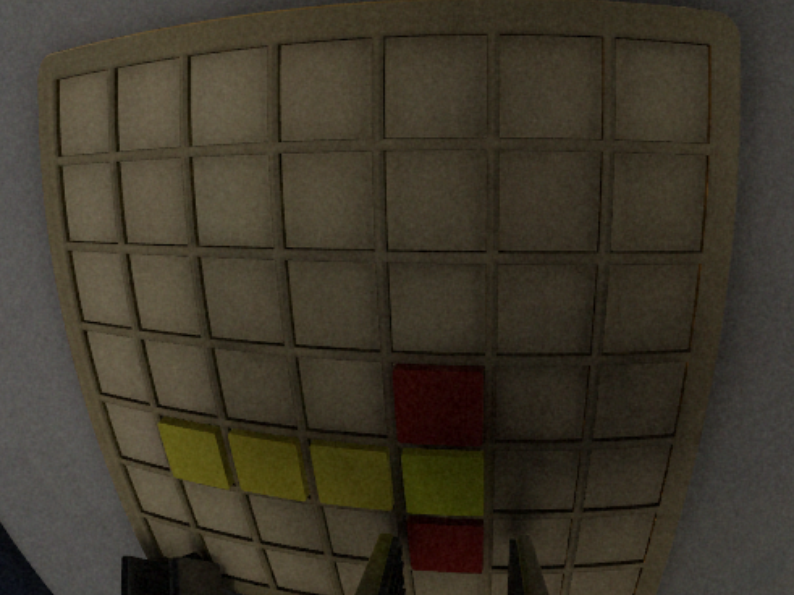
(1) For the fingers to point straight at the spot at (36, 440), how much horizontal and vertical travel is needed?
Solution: 8.1 in to the left and 0.0 in up to line up with the spot at (36, 440).
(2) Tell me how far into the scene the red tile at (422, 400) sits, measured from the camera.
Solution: It's roughly 5.5 in from the lens.
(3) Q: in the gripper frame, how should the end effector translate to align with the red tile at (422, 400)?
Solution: Move the gripper 0.3 in to the left and 2.2 in up.
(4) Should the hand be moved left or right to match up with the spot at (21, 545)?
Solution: From what I can see, left.
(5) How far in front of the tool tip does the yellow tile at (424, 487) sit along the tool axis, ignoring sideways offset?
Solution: I'd say 0.5 in.
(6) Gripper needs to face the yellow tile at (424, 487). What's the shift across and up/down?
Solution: Just 0.4 in to the left and 0.9 in up.
